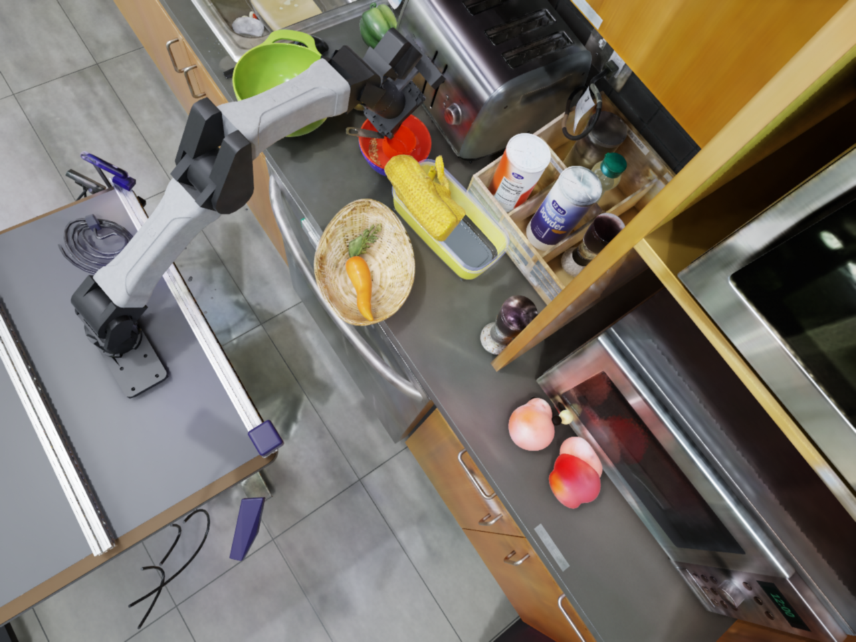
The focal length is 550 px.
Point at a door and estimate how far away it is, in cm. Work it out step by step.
Location: (471, 509)
Edge pixels: (419, 426), (492, 532)
Span in pixels = √((492 − 419)² + (532 − 426)²) = 129 px
True span ≈ 29.7 cm
Distance = focal length × true span ÷ span in pixels = 550 × 29.7 ÷ 129 = 126.6 cm
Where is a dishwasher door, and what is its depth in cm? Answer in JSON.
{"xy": [406, 401], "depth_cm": 118.9}
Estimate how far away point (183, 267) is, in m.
1.862
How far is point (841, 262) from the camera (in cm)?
35.4
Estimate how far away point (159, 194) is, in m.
1.933
